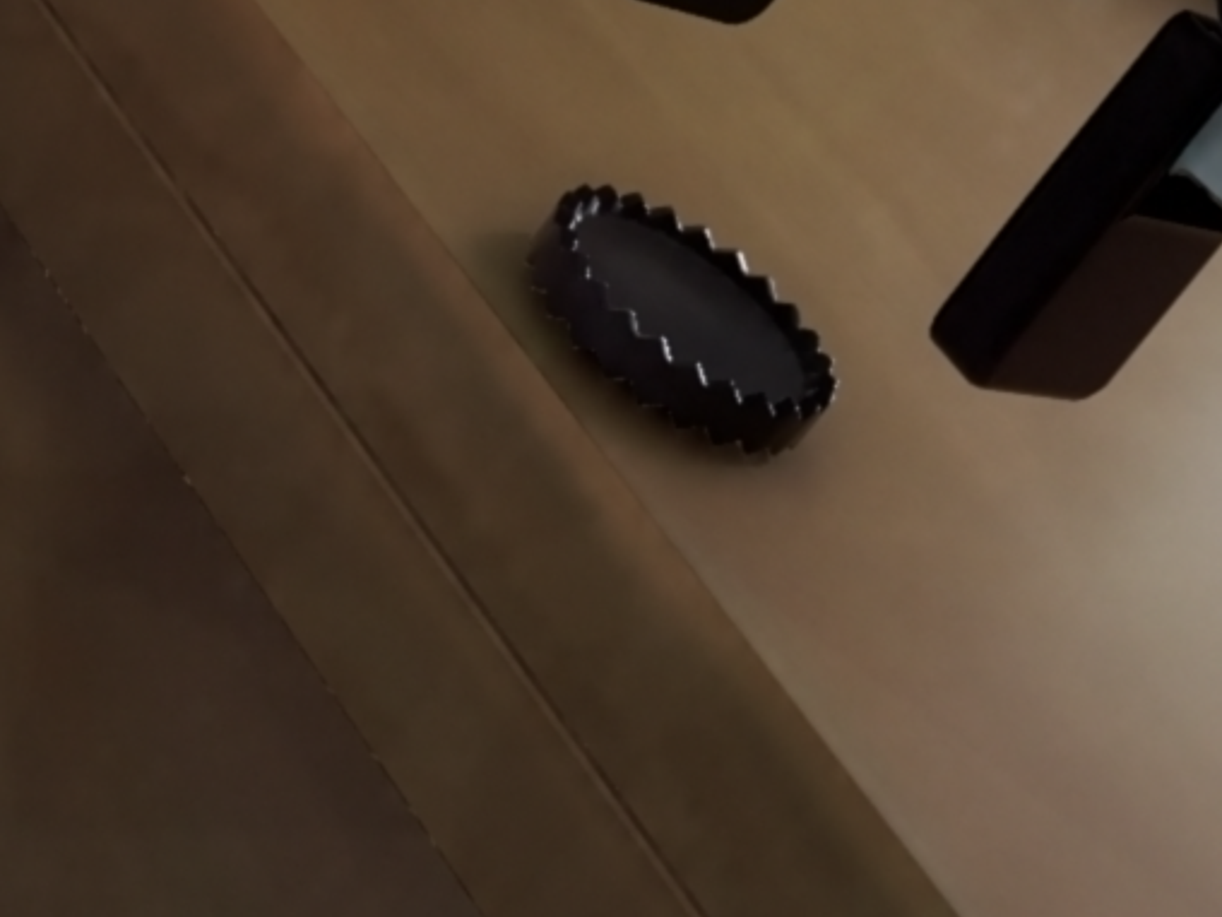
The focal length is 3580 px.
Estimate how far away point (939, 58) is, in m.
0.473
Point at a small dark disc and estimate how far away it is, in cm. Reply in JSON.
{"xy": [758, 395], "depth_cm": 33.1}
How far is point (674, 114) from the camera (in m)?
0.396
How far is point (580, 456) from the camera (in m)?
0.319
